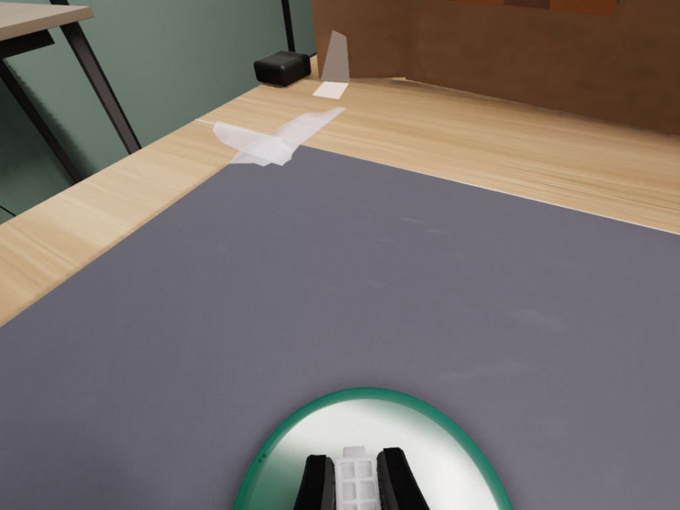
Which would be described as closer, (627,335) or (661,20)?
(627,335)

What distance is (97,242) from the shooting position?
0.703 feet

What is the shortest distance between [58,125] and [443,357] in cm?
190.1

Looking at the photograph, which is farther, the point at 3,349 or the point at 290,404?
the point at 3,349

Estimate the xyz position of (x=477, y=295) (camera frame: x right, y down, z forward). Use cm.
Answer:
(6.7, 2.0, 16.8)

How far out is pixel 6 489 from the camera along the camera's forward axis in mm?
121

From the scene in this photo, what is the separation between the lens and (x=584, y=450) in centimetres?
11.9

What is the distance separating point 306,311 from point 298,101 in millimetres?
265

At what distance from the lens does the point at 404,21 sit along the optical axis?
335mm

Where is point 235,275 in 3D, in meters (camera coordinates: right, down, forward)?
(-0.057, 0.011, 0.186)

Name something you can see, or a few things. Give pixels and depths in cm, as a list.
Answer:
- power brick [299, 66]: 38.4 cm

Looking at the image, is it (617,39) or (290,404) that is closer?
(290,404)

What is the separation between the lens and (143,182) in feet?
0.853

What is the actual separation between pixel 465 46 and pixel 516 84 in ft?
0.191

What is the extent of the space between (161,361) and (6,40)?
3.505ft

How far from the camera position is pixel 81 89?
1.496 metres

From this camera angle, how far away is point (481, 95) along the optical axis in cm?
33.7

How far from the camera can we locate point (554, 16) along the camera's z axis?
0.266 m
